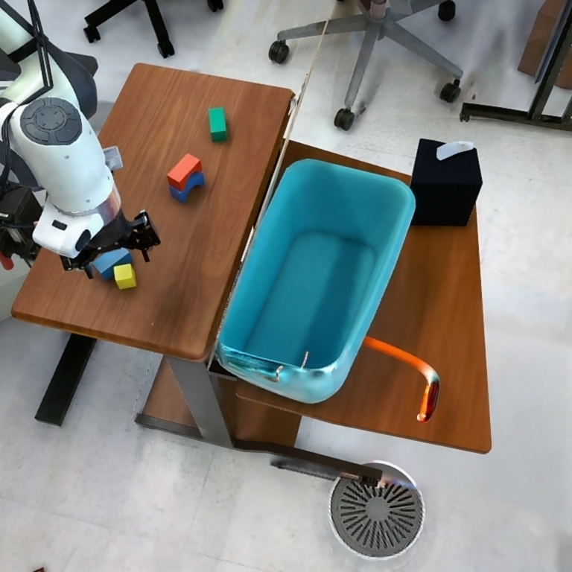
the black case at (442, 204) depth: 1.29 metres
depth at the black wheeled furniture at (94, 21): 2.44 metres
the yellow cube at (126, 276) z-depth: 1.12 metres
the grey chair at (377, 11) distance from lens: 2.24 metres
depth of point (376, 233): 1.30 metres
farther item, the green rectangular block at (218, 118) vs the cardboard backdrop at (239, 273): The green rectangular block
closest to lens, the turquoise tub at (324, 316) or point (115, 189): Point (115, 189)
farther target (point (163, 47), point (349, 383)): Point (163, 47)
